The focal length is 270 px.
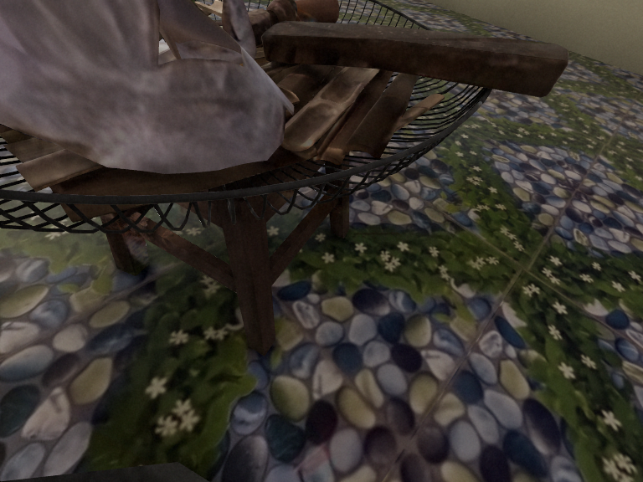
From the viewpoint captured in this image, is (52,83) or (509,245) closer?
(52,83)

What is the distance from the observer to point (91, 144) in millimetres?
120

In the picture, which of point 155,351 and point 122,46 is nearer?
point 122,46

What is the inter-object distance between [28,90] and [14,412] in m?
0.404

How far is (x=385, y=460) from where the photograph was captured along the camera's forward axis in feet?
1.039

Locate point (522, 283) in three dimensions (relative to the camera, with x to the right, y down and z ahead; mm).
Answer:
(383, 80, 508)

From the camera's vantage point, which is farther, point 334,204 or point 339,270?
point 339,270

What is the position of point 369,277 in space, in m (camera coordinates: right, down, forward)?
(0.085, 0.064, 0.472)

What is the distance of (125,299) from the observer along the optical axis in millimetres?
394

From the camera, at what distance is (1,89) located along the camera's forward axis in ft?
0.294

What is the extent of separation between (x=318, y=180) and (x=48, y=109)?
0.105 metres

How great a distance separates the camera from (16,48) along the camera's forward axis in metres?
0.082

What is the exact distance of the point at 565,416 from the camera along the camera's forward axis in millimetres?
372

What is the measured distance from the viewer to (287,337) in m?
0.390

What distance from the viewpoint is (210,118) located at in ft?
0.400

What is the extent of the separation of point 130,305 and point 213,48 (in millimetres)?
361

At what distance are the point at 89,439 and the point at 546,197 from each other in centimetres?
98.7
